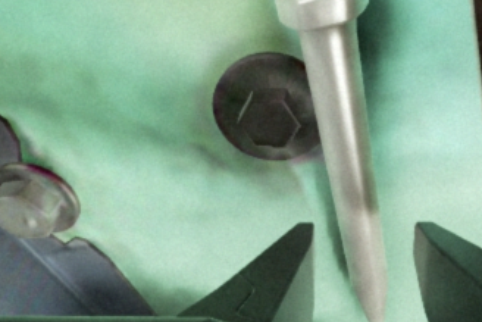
The metal bolt at pixel x=31, y=193, left of the hand or right of it? Tell me briefly. Left, judging by the image.
From the jaws, how far left or right is point x=27, y=134, in mm? Answer in a sentence. It's 96mm to the left.
In which lateral direction, left or right, does point x=9, y=97 sit relative to the gripper? Tell me briefly. Left, I think.
what's the forward distance to the metal bolt at pixel x=31, y=193 from the fingertips along the gripper's axis
Report lengths in mm. Tell me briefly. 12mm.
How far does the arm still need to advance before the fingertips are even with point x=22, y=3, in mm? Tell me briefly. 6mm.
